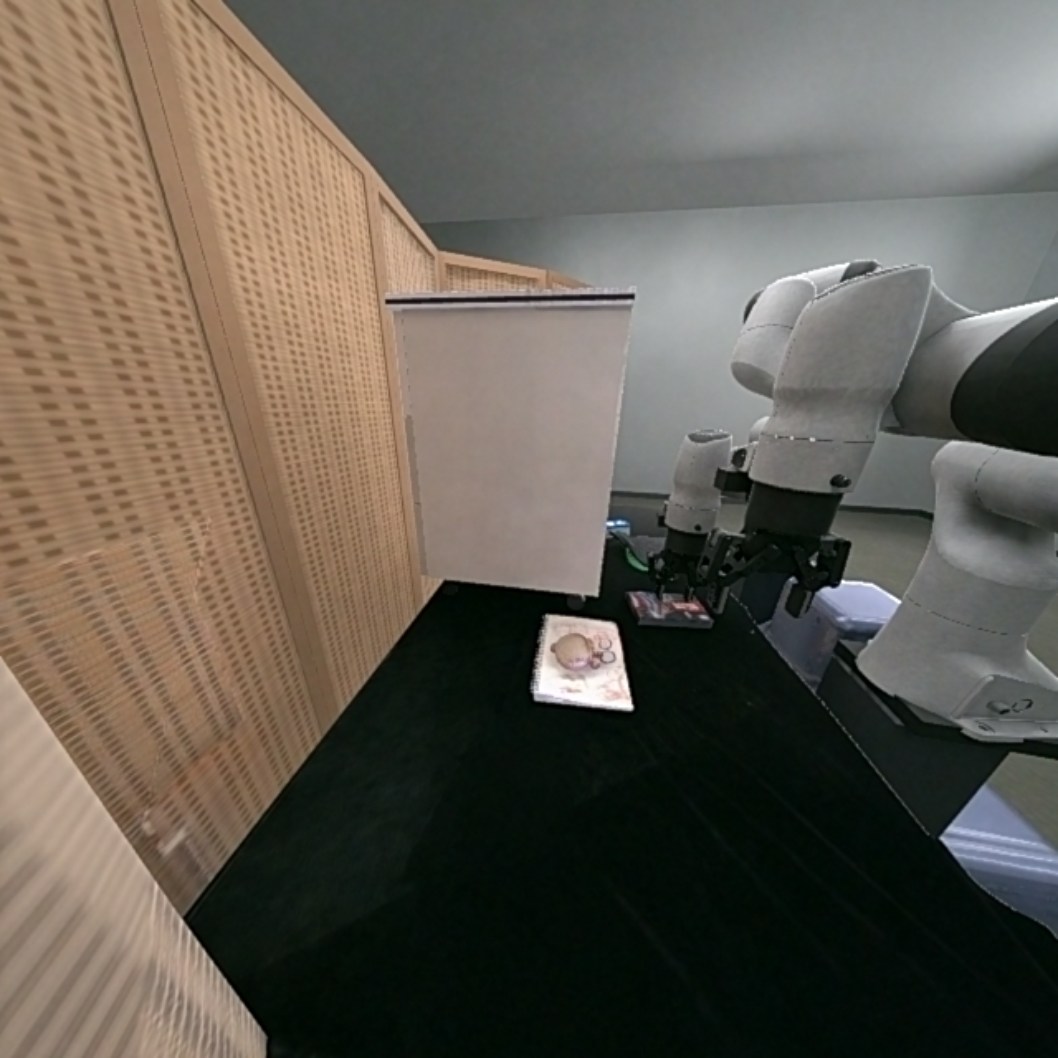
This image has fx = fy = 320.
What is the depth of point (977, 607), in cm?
41.5
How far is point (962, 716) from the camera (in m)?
0.444
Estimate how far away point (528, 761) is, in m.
0.403
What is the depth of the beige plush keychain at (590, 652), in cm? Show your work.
Real size ≈ 10.7 cm
Opposite edges: (552, 652), (613, 652)
Size in the image = 613 - 552 = 61 px
Distance = focal length × real size / size in the image = 320 × 10.7 / 61 = 56.1 cm
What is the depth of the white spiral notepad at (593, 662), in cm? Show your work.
Real size ≈ 14.4 cm
Opposite edges: (539, 657), (624, 666)
Size in the image = √((624 - 539)² + (666 - 657)²) = 85 px
Distance = focal length × real size / size in the image = 320 × 14.4 / 85 = 54.2 cm
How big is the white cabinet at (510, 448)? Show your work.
Real size ≈ 52.4 cm
Opposite edges: (510, 290), (510, 586)
Size in the image = 586 - 290 = 296 px
